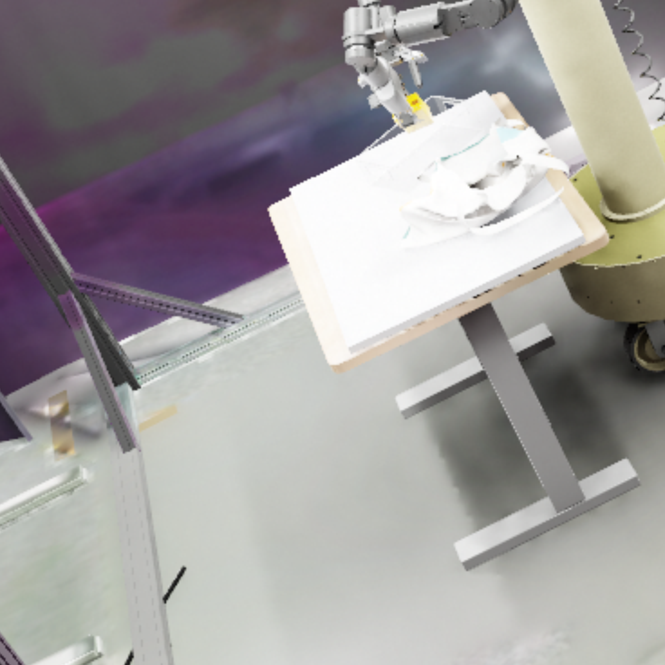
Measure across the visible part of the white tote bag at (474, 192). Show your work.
Actual size ≈ 35.7 cm
Edge pixels: (401, 239), (547, 146)
Size in pixels = √((547 − 401)² + (239 − 146)²) = 173 px
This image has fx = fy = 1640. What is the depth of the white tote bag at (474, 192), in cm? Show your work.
Depth = focal length × actual size ÷ size in pixels = 1640 × 35.7 ÷ 173 = 338.4 cm
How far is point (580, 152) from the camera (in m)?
4.81
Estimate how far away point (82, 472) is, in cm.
450.8
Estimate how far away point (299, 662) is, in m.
3.53
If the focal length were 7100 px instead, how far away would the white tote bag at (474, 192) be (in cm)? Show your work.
Depth = focal length × actual size ÷ size in pixels = 7100 × 35.7 ÷ 173 = 1465.1 cm
